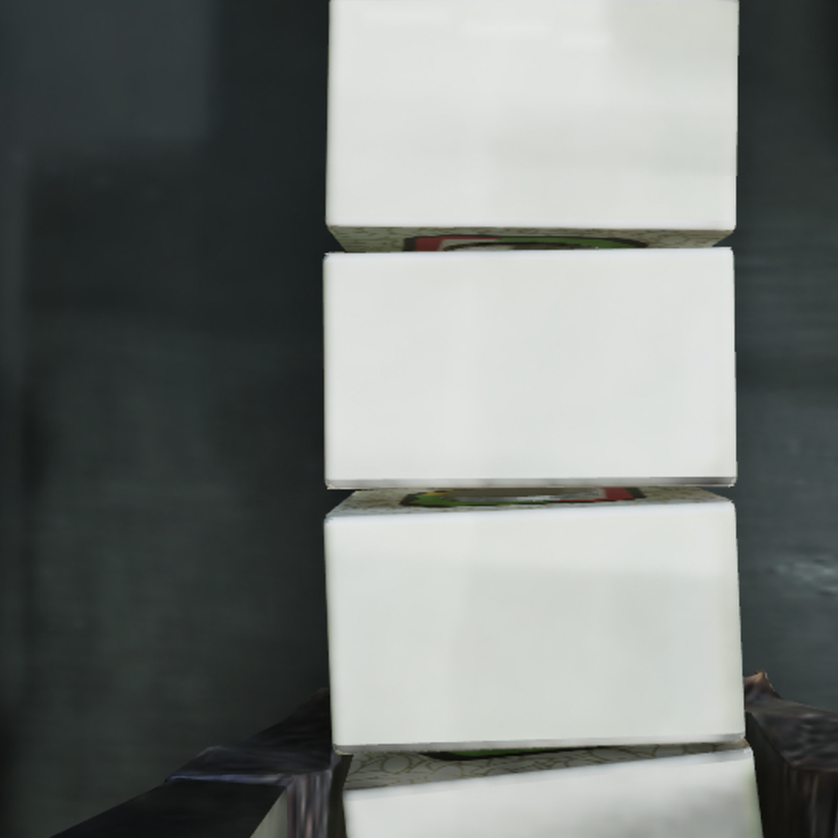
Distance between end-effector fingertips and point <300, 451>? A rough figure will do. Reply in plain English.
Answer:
Close to 5 centimeters.
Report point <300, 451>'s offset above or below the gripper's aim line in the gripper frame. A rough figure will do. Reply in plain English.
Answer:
The up/down move of the end effector in its own frame that lines it up with point <300, 451> is 1 centimeter up.
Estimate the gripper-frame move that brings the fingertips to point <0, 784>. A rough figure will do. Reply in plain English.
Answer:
I'd say 7 centimeters to the left, 3 centimeters down and 2 centimeters forward.
